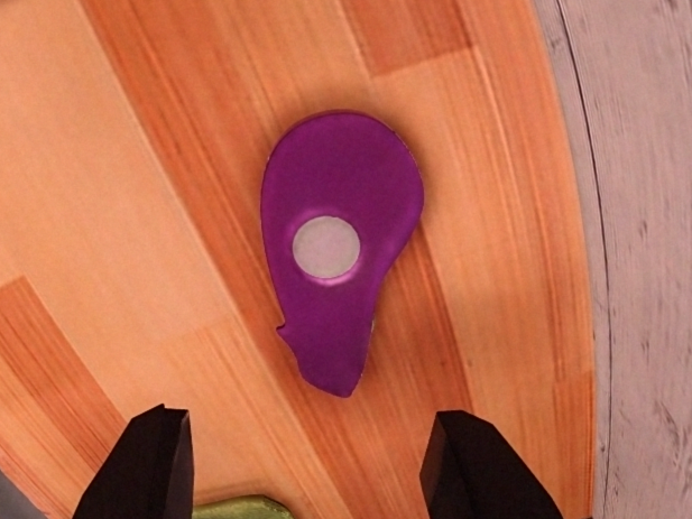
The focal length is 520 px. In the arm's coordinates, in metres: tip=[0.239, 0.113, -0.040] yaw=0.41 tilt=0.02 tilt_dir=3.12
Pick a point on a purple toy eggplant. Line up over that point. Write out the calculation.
Purple toy eggplant: pixel (328, 258)
Where the gripper would land: (309, 332)
Offset right in the image ≈ 0.005 m
Offset up in the image ≈ 0.024 m
Image right, in the arm's axes = (cos(yaw), sin(yaw)) = (cos(0.41), sin(0.41)) = (0.917, 0.399)
Image up, in the arm's axes = (-sin(yaw), cos(yaw)) = (-0.399, 0.917)
Move = offset right × image right + offset up × image up = 0.005 × (0.917, 0.399) + 0.024 × (-0.399, 0.917) = (-0.005, 0.024) m
Target = tip + move = (0.239, 0.113) + (-0.005, 0.024) = (0.234, 0.137) m
Distance to move = √((-0.005)² + 0.024²) = 0.025 m
Lined up before moving (within 0.02 m)? 0.025 ≥ 0.02, so no
